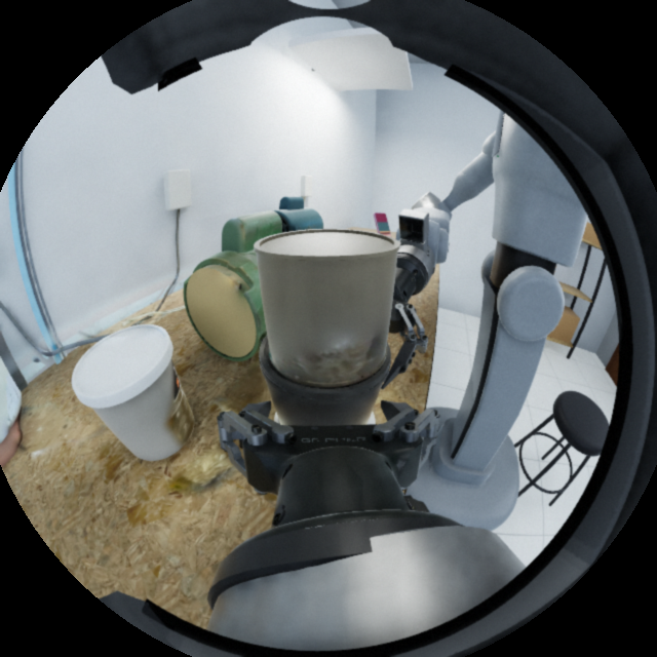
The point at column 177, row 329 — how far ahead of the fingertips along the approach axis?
24.8 cm
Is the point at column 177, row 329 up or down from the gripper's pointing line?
up
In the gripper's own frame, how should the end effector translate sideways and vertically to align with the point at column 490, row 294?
36.9 cm to the right, 14.2 cm up
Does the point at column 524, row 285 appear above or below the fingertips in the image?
above
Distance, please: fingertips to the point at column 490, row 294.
44.8 cm
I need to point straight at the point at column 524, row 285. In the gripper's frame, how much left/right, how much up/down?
33.9 cm to the right, 14.0 cm up
